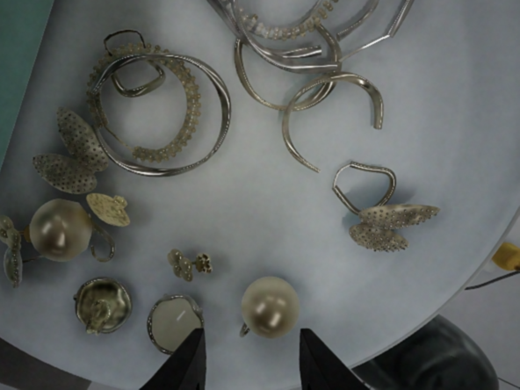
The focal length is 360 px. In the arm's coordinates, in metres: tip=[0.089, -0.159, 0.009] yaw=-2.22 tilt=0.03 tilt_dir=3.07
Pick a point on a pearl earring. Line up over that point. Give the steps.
Pearl earring: at (266, 306)
Where the gripper would land: (251, 327)
Gap right in the picture ≈ 0.005 m
Gap up in the picture ≈ 0.009 m
Picture right, in the arm's axes = (cos(yaw), sin(yaw)) = (cos(-2.22), sin(-2.22)) = (-0.605, -0.797)
Picture up, in the arm's axes = (-sin(yaw), cos(yaw)) = (0.797, -0.605)
Move = gap right · picture right + gap up · picture up = 0.005 · (-0.605, -0.797) + 0.009 · (0.797, -0.605) = (0.004, -0.009) m
Target = tip + move = (0.089, -0.159) + (0.004, -0.009) = (0.093, -0.168) m
Length of the move = √(0.004² + (-0.009)²) = 0.010 m
Lined up before moving (within 0.02 m)? 0.010 < 0.02, so yes
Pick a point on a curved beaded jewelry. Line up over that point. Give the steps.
Curved beaded jewelry: at (92, 102)
Where the gripper would land: (251, 327)
Gap right in the picture ≈ -0.046 m
Gap up in the picture ≈ 0.072 m
Picture right, in the arm's axes = (cos(yaw), sin(yaw)) = (cos(-2.22), sin(-2.22)) = (-0.605, -0.797)
Picture up, in the arm's axes = (-sin(yaw), cos(yaw)) = (0.797, -0.605)
Move = gap right · picture right + gap up · picture up = -0.046 · (-0.605, -0.797) + 0.072 · (0.797, -0.605) = (0.085, -0.007) m
Target = tip + move = (0.089, -0.159) + (0.085, -0.007) = (0.174, -0.166) m
Length of the move = √(0.085² + (-0.007)²) = 0.085 m
Lined up before moving (within 0.02 m)? 0.085 ≥ 0.02, so no
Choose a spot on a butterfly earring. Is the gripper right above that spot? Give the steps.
Butterfly earring: at (93, 155)
Where the gripper would land: (251, 327)
Gap right in the picture ≈ -0.047 m
Gap up in the picture ≈ 0.056 m
Picture right, in the arm's axes = (cos(yaw), sin(yaw)) = (cos(-2.22), sin(-2.22)) = (-0.605, -0.797)
Picture up, in the arm's axes = (-sin(yaw), cos(yaw)) = (0.797, -0.605)
Move = gap right · picture right + gap up · picture up = -0.047 · (-0.605, -0.797) + 0.056 · (0.797, -0.605) = (0.073, 0.004) m
Target = tip + move = (0.089, -0.159) + (0.073, 0.004) = (0.162, -0.155) m
Length of the move = √(0.073² + 0.004²) = 0.073 m
Lined up (within 0.02 m)? 0.073 ≥ 0.02, so no
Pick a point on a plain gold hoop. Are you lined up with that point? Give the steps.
Plain gold hoop: at (237, 46)
Where the gripper would land: (251, 327)
Gap right in the picture ≈ -0.002 m
Gap up in the picture ≈ 0.086 m
Picture right, in the arm's axes = (cos(yaw), sin(yaw)) = (cos(-2.22), sin(-2.22)) = (-0.605, -0.797)
Picture up, in the arm's axes = (-sin(yaw), cos(yaw)) = (0.797, -0.605)
Move = gap right · picture right + gap up · picture up = -0.002 · (-0.605, -0.797) + 0.086 · (0.797, -0.605) = (0.070, -0.050) m
Target = tip + move = (0.089, -0.159) + (0.070, -0.050) = (0.159, -0.209) m
Length of the move = √(0.070² + (-0.050)²) = 0.086 m
Lined up (within 0.02 m)? 0.086 ≥ 0.02, so no
